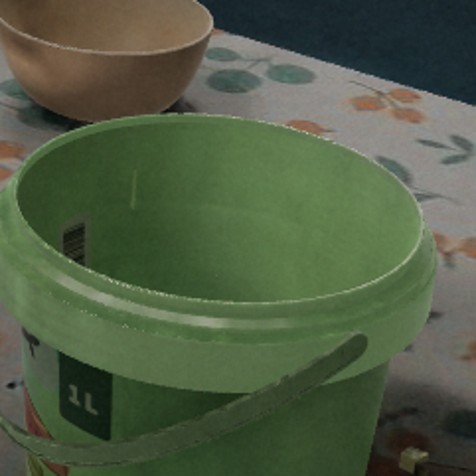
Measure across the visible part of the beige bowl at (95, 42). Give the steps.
Actual span: about 10.6 cm
Edge pixels: (1, 49), (206, 49)
Span in pixels = 206 - 1 = 205 px
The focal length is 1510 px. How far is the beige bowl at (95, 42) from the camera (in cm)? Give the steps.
Distance from the camera = focal length * actual span / span in pixels = 1510 * 10.6 / 205 = 78.1 cm
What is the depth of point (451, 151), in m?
0.855
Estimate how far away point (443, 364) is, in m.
0.659
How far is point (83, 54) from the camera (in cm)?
76.2
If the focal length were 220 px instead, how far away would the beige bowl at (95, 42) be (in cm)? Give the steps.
Distance from the camera = focal length * actual span / span in pixels = 220 * 10.6 / 205 = 11.4 cm
